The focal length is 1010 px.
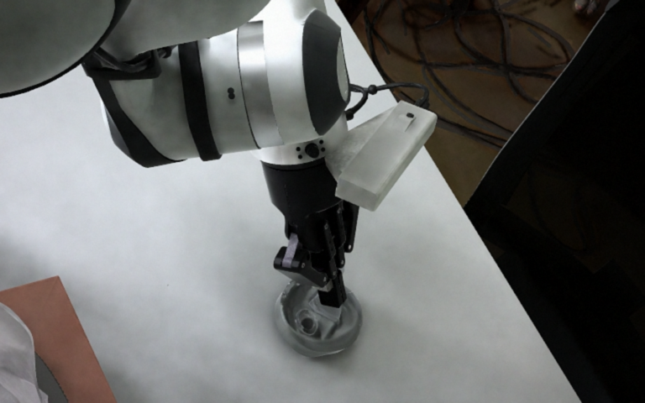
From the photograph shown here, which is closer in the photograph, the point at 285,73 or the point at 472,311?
the point at 285,73

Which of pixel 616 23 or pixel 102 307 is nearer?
pixel 102 307

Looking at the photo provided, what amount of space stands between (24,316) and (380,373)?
396 mm

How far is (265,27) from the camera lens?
2.386 feet

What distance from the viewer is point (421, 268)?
3.616 feet

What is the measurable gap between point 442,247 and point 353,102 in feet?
0.664

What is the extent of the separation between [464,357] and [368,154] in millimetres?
322

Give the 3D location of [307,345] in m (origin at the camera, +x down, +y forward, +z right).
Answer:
(0.135, 0.954, -0.014)

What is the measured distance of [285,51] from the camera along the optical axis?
71.3 centimetres

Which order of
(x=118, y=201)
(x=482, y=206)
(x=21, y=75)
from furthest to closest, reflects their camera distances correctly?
(x=482, y=206) > (x=118, y=201) > (x=21, y=75)

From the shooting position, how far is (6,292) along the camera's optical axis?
0.728 metres

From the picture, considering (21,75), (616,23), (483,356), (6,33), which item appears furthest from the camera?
(616,23)

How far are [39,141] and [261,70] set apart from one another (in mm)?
335

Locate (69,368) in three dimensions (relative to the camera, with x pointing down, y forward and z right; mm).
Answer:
(118, 717, -179)

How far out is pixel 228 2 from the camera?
51.4cm

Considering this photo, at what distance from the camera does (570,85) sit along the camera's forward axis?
1.190 meters

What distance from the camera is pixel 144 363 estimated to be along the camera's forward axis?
0.886m

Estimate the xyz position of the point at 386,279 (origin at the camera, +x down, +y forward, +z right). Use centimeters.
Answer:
(8.2, 107.0, 6.8)

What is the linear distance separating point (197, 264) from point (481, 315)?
1.083 feet

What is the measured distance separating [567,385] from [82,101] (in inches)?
23.53

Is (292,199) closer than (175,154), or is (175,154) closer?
(175,154)

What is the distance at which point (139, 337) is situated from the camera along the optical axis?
35.31 inches

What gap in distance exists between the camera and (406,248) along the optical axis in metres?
1.107
